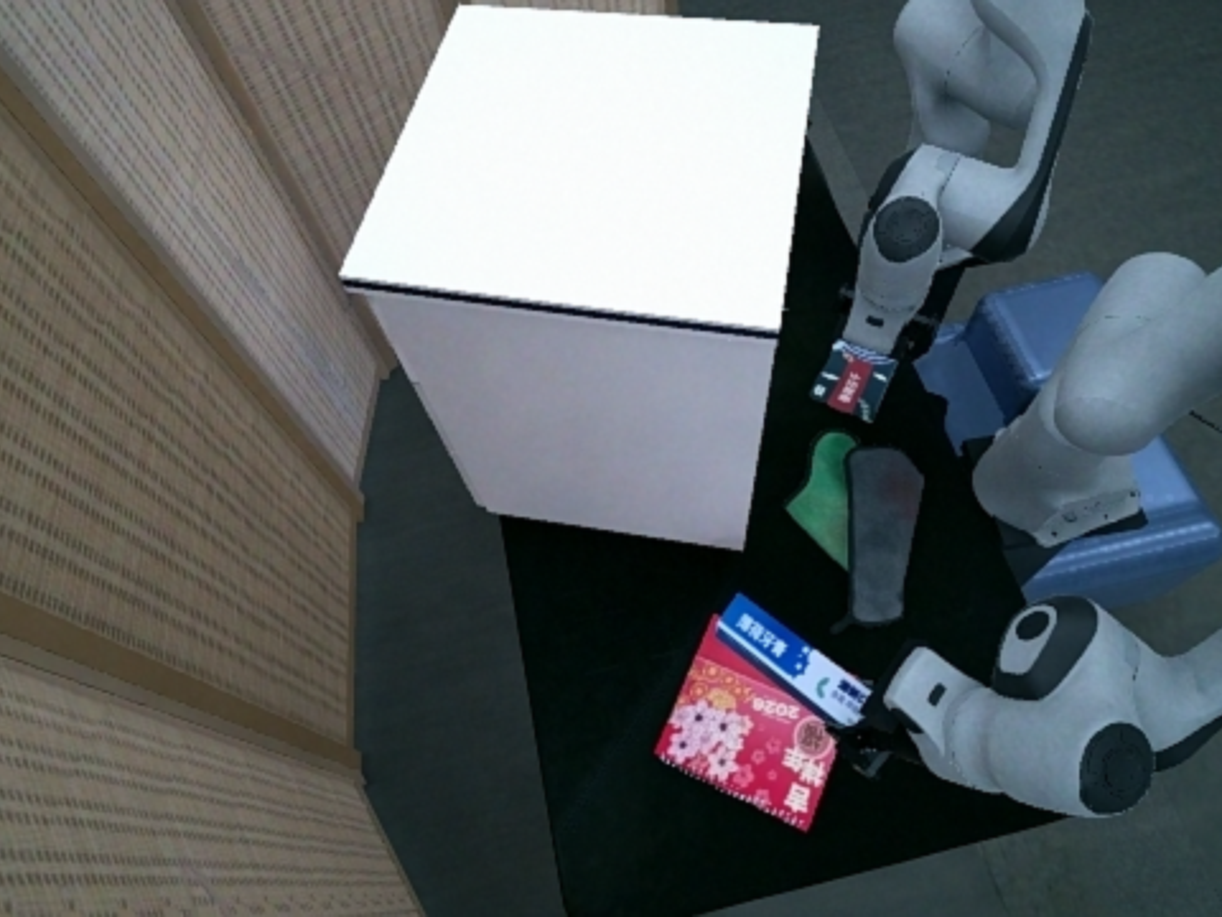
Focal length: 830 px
Edge to edge, the white cabinet spans 0.394 metres.
The distance of the blue toothpaste box at pixel 775,650 from the white cabinet at pixel 556,202 is about 0.544 metres.
The overall length of the white cabinet works out to 0.628 metres.
Measured from the camera, the cloth is 1.194 metres away.
The depth of the white cabinet is 0.778 metres.
